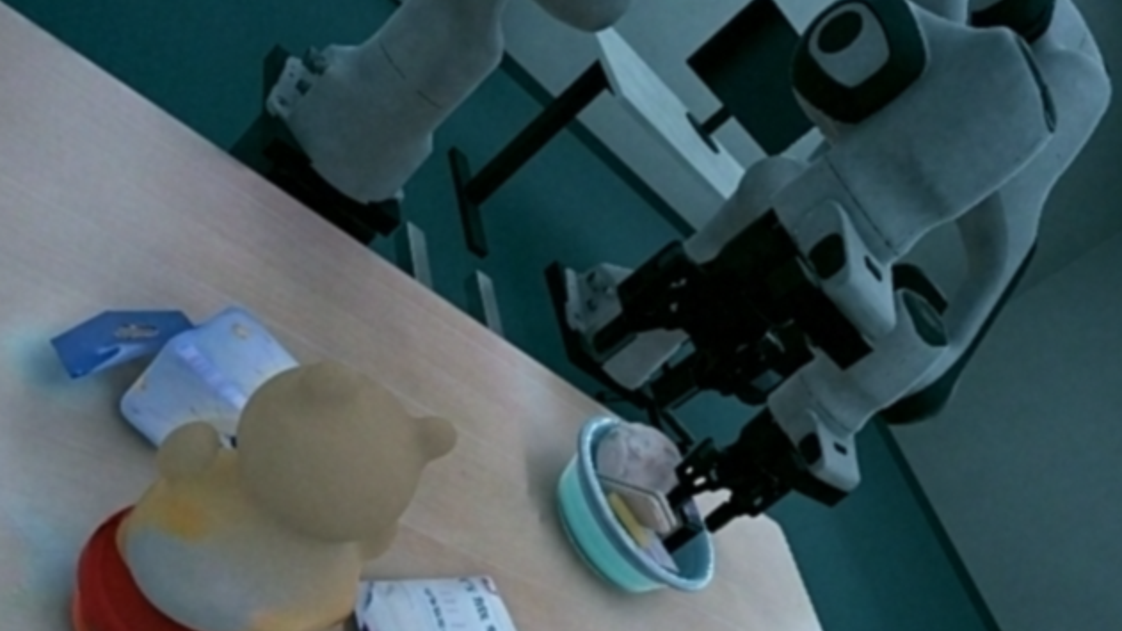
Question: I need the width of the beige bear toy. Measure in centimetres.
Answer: The width of the beige bear toy is about 13 cm.

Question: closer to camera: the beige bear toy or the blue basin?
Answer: From the camera's viewpoint, the closer of the beige bear toy and the blue basin is the beige bear toy.

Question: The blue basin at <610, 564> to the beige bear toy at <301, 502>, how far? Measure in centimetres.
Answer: Measured point to point, the blue basin at <610, 564> and the beige bear toy at <301, 502> are 59 cm apart.

